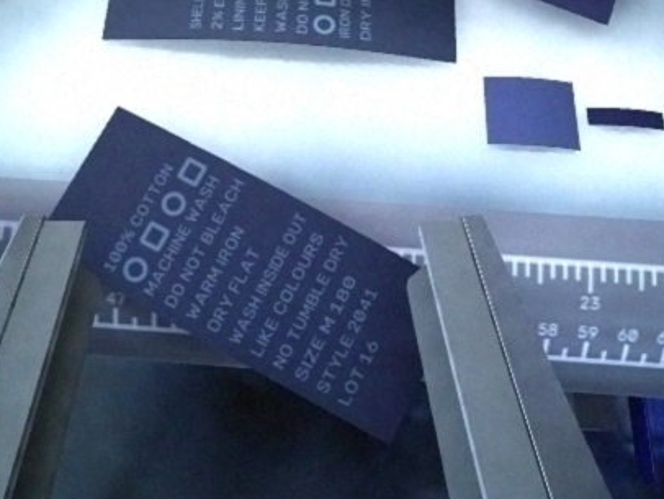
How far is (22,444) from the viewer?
9.2 cm

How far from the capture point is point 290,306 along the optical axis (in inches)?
6.26

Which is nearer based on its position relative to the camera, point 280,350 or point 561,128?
point 280,350

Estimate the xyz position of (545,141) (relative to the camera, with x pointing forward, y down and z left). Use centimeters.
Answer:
(17.6, -2.9, -5.5)

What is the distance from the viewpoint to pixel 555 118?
179 millimetres

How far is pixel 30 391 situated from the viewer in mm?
96

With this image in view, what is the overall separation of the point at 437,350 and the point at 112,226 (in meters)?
0.08

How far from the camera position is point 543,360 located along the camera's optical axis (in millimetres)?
106

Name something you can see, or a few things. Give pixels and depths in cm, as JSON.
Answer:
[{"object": "dark rectangular label", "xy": [185, 244], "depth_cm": 15.8}, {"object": "narrow dark fabric scrap", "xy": [599, 113], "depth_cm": 18.1}, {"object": "small navy fabric scrap", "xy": [540, 123], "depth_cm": 17.7}]

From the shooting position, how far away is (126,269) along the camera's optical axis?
6.17 inches

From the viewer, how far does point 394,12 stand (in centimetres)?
18.1

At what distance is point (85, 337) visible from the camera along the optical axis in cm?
12.3

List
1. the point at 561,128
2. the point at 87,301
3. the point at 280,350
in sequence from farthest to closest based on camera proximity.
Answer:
the point at 561,128
the point at 280,350
the point at 87,301

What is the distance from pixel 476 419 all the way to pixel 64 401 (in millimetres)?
67

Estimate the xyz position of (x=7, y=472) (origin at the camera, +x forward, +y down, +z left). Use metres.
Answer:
(0.088, 0.029, 0.043)

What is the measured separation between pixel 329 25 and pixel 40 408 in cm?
12.0

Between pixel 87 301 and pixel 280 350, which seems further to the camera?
pixel 280 350

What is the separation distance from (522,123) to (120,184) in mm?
105
